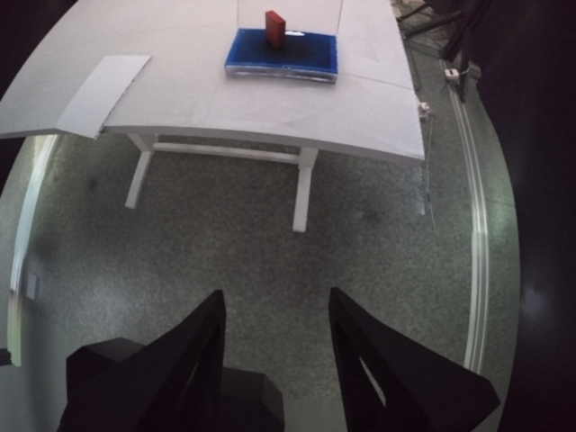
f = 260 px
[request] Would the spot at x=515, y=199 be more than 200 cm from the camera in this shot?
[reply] Nope
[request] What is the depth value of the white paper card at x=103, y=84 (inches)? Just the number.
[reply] 11.0
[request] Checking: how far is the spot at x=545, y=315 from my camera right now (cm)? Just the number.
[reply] 60.9
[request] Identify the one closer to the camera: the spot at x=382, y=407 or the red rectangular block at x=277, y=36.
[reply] spot at x=382, y=407
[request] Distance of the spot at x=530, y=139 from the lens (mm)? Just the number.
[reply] 774
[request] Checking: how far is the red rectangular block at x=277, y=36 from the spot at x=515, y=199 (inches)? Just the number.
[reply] 48.9
